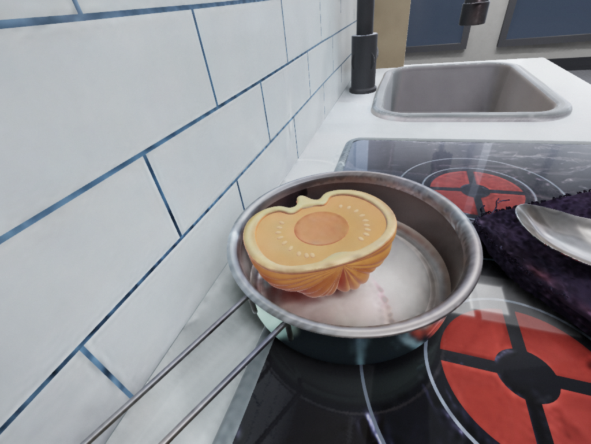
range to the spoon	11.8 centimeters
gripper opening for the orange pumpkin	5.5 centimeters
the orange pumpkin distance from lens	10.6 centimeters
